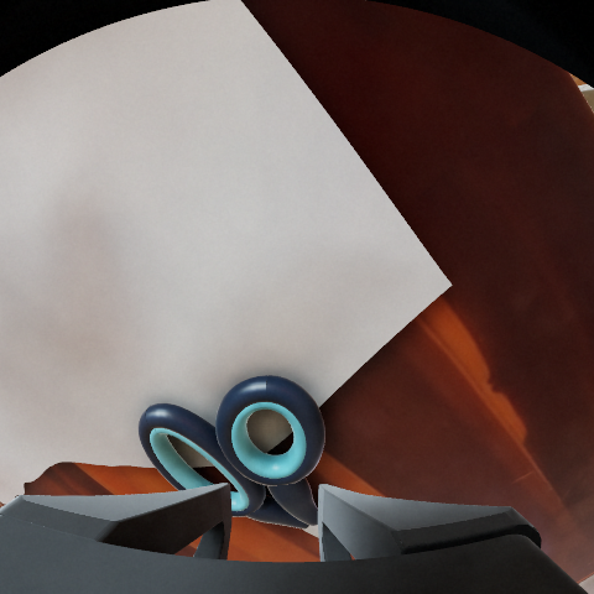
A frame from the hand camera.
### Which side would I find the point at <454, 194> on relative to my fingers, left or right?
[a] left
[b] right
b

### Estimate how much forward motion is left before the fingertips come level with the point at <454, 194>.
0.6 inches

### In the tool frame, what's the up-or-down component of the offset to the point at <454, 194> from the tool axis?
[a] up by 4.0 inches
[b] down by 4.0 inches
a

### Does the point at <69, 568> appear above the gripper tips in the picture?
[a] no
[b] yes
a

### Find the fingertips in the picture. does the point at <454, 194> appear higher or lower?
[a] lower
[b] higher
b

